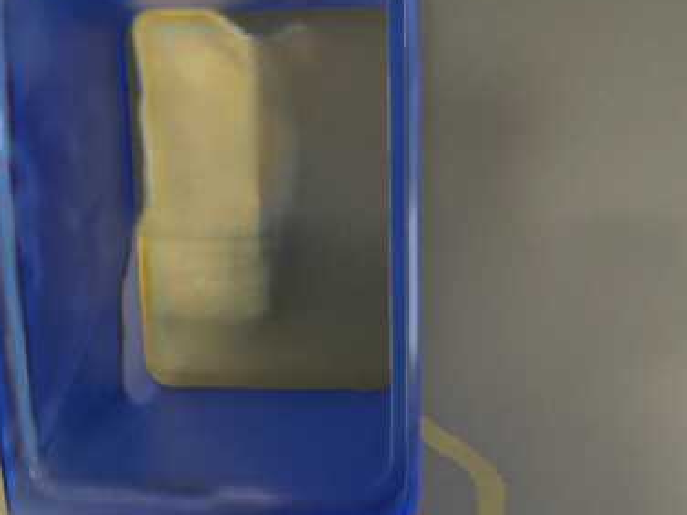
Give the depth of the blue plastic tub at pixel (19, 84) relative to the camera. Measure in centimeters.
21.0 centimeters.
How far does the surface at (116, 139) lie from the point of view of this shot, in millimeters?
265 millimeters.
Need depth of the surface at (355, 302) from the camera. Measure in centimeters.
27.3 centimeters.
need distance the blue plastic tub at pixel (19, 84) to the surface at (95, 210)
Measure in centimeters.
5.1 centimeters.
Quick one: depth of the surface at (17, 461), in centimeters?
21.2 centimeters.
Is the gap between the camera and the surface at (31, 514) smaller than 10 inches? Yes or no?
Yes.
